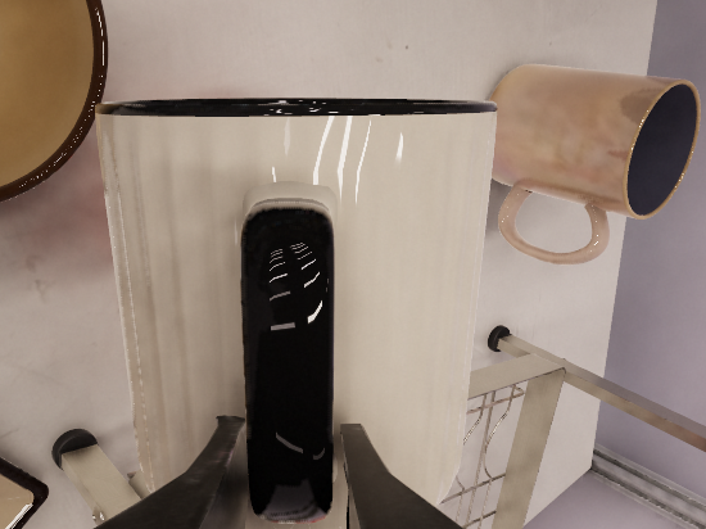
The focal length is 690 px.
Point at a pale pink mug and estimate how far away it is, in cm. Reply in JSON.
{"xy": [636, 120], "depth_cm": 41.1}
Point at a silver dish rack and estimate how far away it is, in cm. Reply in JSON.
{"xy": [548, 387], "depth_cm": 56.9}
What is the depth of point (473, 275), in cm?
15.1
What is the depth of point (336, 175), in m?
0.122
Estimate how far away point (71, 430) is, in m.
0.372
